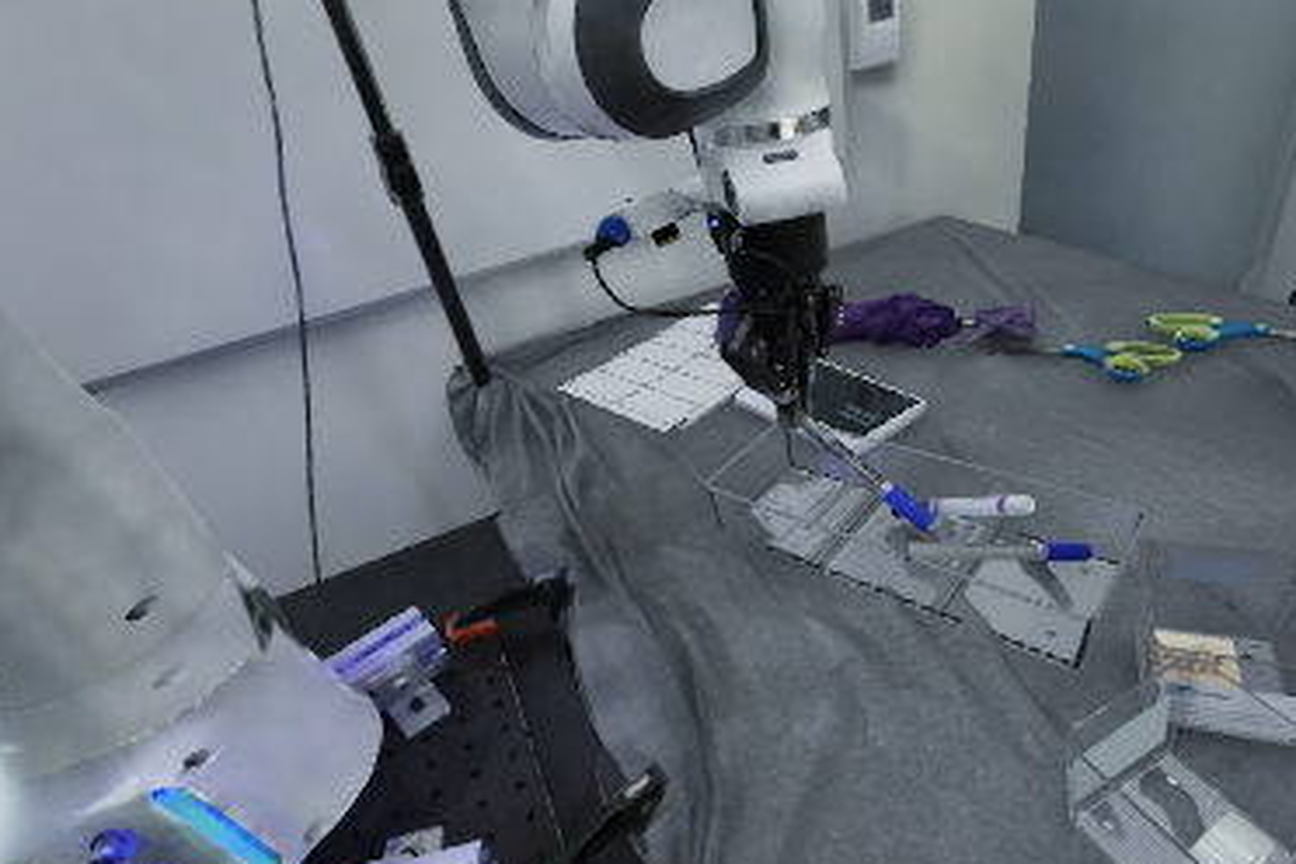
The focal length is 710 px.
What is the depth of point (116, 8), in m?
0.742
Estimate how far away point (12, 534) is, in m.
0.264
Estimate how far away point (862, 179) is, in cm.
123.1
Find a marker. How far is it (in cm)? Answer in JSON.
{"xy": [977, 552], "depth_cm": 52.9}
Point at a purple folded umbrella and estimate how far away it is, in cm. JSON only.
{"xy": [911, 308], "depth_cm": 89.3}
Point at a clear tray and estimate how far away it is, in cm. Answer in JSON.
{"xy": [1196, 719], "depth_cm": 40.7}
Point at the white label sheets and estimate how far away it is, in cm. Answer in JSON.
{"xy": [653, 367], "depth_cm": 97.0}
